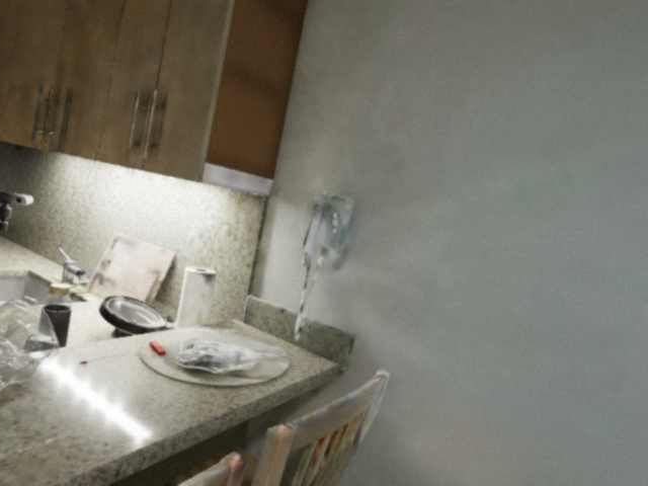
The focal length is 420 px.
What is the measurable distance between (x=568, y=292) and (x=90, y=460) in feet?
3.438

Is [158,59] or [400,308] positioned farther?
[158,59]

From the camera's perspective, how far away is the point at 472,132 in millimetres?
1137

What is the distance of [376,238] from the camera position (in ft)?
4.226

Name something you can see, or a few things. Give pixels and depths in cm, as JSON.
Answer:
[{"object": "cabinet door", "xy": [179, 118], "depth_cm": 131.8}, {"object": "cutting board", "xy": [140, 272], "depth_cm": 183.0}, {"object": "cupboard door", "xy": [78, 130], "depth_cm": 165.6}, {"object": "woven placemat", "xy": [268, 362], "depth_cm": 121.4}]

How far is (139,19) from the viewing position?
1461 mm

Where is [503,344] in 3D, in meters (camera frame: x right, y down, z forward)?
(0.471, 0.266, 1.070)

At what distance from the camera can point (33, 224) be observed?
251.1cm

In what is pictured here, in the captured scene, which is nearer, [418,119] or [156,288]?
[418,119]

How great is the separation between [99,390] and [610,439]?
114.8 cm

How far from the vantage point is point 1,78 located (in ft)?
6.817

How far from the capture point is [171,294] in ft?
5.877

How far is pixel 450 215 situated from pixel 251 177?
2.233 ft

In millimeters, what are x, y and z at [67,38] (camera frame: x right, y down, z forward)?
(-1042, -830, 1735)

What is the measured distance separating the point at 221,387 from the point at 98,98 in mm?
1204

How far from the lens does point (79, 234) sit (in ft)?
7.296

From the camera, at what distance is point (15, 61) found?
6.553ft

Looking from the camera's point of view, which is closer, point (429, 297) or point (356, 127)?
point (429, 297)
